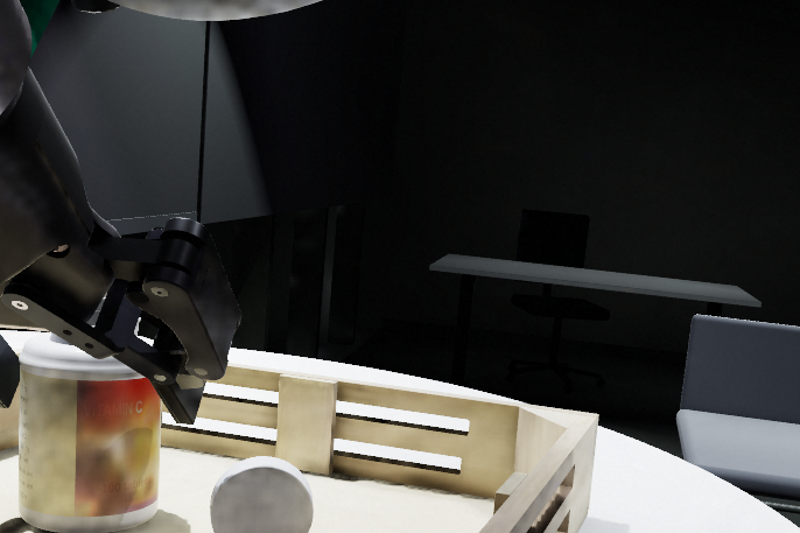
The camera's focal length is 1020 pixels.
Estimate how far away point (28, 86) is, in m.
0.29
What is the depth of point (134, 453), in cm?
41.4
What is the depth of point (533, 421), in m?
0.48
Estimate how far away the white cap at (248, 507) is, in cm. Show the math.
True size ≈ 3.9 cm
Opposite edges: (210, 507), (313, 507)
Apparent size = 313 − 210 = 103 px
Depth = focal length × true size ÷ apparent size = 1020 × 3.9 ÷ 103 = 38.6 cm
